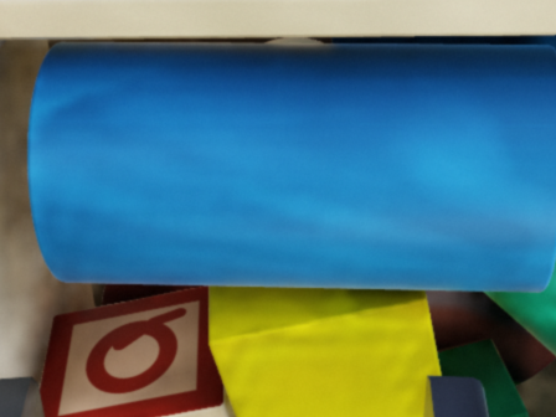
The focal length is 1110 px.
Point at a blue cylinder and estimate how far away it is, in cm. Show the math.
Pixel: (382, 129)
Endpoints: (295, 287), (297, 43)
Apparent span = sqrt((297 - 295)**2 + (287 - 43)**2) = 244 px
Actual span ~ 2.8 cm
Distance = focal length * actual span / apparent span = 1110 * 2.8 / 244 = 12.7 cm
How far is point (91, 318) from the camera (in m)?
0.175
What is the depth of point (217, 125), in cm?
12.2
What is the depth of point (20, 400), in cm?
12.7
